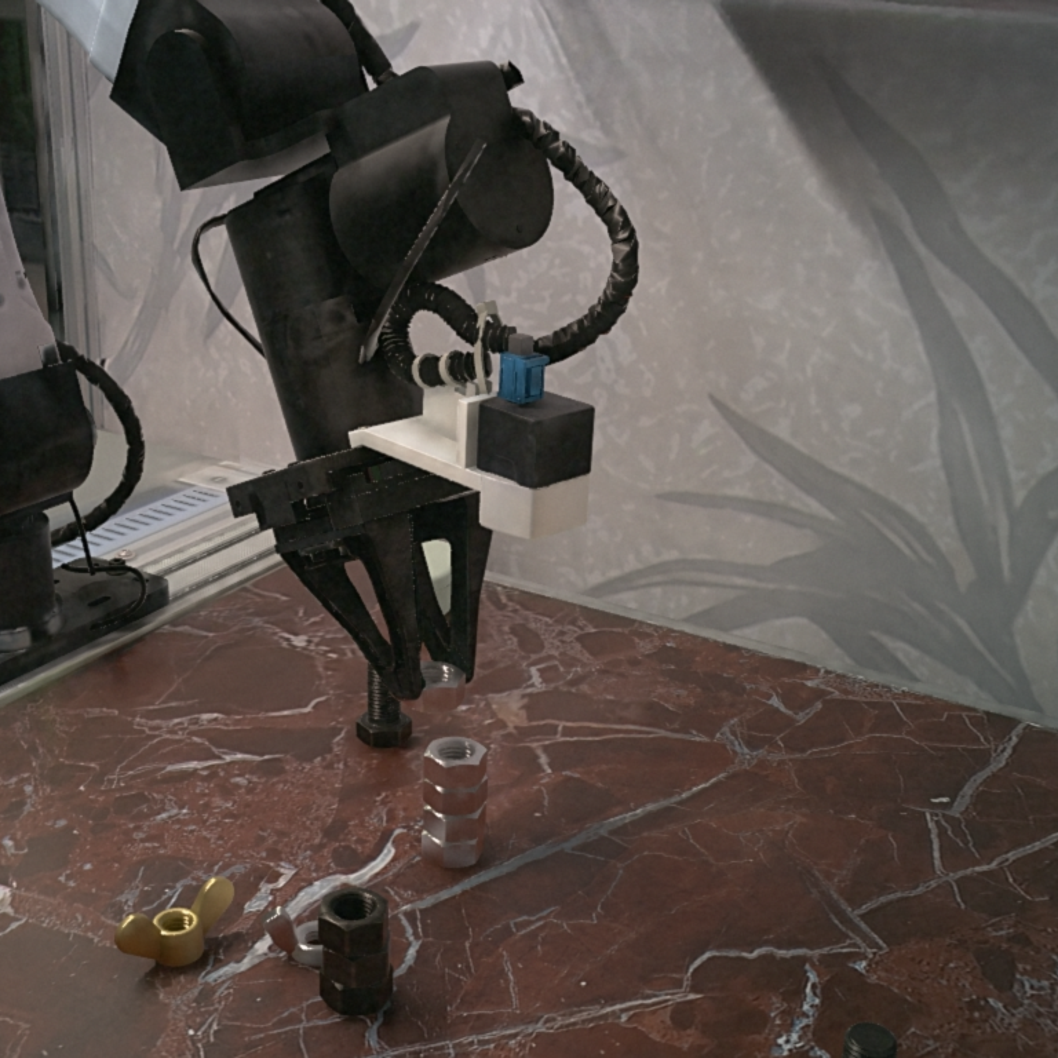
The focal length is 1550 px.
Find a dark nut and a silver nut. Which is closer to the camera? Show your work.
Dark nut: at (357, 922), depth: about 53.9 cm
Silver nut: at (441, 681), depth: about 63.3 cm
Compare the depths: 53.9 < 63.3
Closer: dark nut
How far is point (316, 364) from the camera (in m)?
0.596
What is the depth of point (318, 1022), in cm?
55.1
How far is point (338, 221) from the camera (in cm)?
57.2
